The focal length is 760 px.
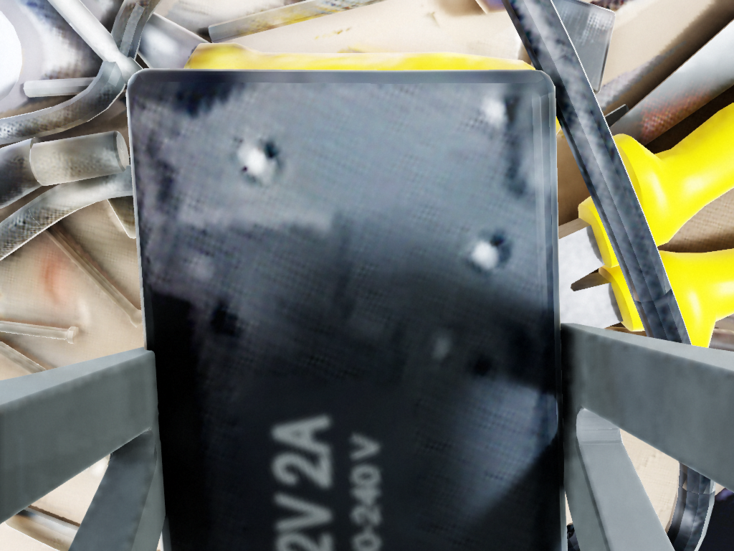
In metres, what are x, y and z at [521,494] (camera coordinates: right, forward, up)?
(0.021, 0.104, -0.030)

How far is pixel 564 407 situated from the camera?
10.5 centimetres

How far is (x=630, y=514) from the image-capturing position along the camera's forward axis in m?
0.091

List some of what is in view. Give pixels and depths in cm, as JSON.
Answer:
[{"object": "small screw", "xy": [107, 287], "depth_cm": 20.1}, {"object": "cylinder", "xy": [41, 168], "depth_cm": 17.4}]

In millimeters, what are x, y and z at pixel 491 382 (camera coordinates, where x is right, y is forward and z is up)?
(16, 100, -14)

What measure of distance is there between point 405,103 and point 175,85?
0.092 feet

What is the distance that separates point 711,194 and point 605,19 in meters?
0.050

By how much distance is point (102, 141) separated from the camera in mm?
174

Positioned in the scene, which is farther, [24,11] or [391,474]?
[24,11]

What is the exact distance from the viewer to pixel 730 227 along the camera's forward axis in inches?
8.04

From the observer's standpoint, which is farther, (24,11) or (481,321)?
(24,11)

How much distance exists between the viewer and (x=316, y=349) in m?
0.099

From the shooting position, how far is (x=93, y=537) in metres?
0.092

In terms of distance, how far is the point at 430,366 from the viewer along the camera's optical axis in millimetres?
100

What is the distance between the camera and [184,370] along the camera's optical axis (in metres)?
0.100

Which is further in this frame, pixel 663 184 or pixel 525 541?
pixel 663 184

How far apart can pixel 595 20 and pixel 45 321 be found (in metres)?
0.163

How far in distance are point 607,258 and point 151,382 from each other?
0.118m
